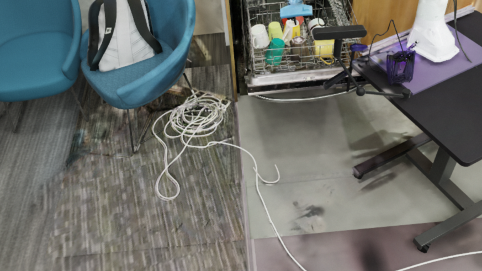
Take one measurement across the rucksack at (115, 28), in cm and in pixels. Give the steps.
Real span: about 35.9 cm
Endpoints: (88, 37), (150, 18)
Span in pixels = sqrt((150 - 88)^2 + (37 - 18)^2) = 65 px
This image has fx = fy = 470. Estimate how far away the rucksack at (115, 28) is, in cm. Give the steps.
Depth = focal length * real span / span in pixels = 470 * 35.9 / 65 = 259.6 cm
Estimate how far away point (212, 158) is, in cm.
268.0
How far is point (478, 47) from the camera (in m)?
2.033
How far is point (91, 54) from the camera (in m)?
2.594
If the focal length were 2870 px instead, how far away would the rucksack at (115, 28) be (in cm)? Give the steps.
Depth = focal length * real span / span in pixels = 2870 * 35.9 / 65 = 1585.1 cm
